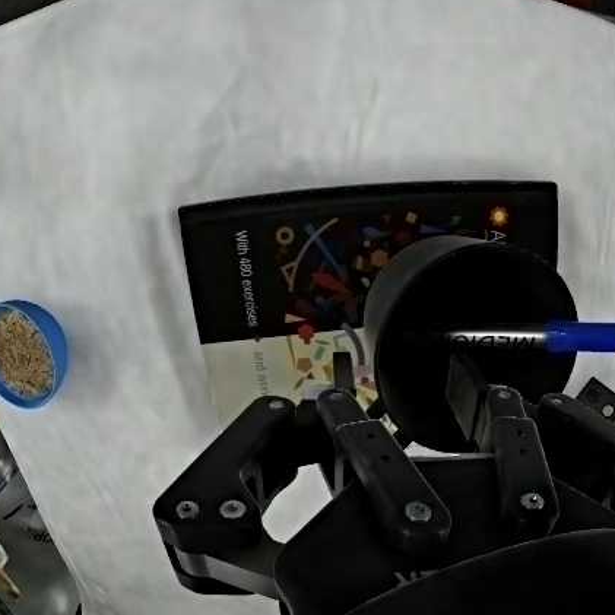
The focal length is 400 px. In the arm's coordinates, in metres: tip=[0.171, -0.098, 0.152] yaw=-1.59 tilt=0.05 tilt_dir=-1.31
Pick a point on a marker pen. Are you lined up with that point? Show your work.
Marker pen: at (412, 330)
Spot straight below the gripper: (370, 312)
Gap right in the picture ≈ 0.027 m
Gap up in the picture ≈ -0.010 m
Picture right, in the arm's axes = (cos(yaw), sin(yaw)) = (cos(-1.59), sin(-1.59)) = (-0.019, -1.000)
Picture up, in the arm's axes = (-sin(yaw), cos(yaw)) = (1.000, -0.019)
Move = gap right * picture right + gap up * picture up = 0.027 * (-0.019, -1.000) + (-0.010) * (1.000, -0.019) = (-0.011, -0.027) m
Goal = tip + move = (0.171, -0.098) + (-0.011, -0.027) = (0.160, -0.125) m
Length of the move = sqrt((-0.011)^2 + (-0.027)^2) = 0.029 m
Lined up (within 0.02 m)? 0.029 >= 0.02, so no
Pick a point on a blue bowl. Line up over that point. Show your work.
Blue bowl: at (37, 357)
Spot straight below the gripper: (370, 312)
Gap right in the picture ≈ -0.276 m
Gap up in the picture ≈ -0.045 m
Picture right, in the arm's axes = (cos(yaw), sin(yaw)) = (cos(-1.59), sin(-1.59)) = (-0.019, -1.000)
Picture up, in the arm's axes = (-sin(yaw), cos(yaw)) = (1.000, -0.019)
Move = gap right * picture right + gap up * picture up = -0.276 * (-0.019, -1.000) + (-0.045) * (1.000, -0.019) = (-0.040, 0.277) m
Goal = tip + move = (0.171, -0.098) + (-0.040, 0.277) = (0.131, 0.179) m
Length of the move = sqrt((-0.040)^2 + 0.277^2) = 0.280 m
Lined up to begin with (within 0.02 m)? 0.280 >= 0.02, so no
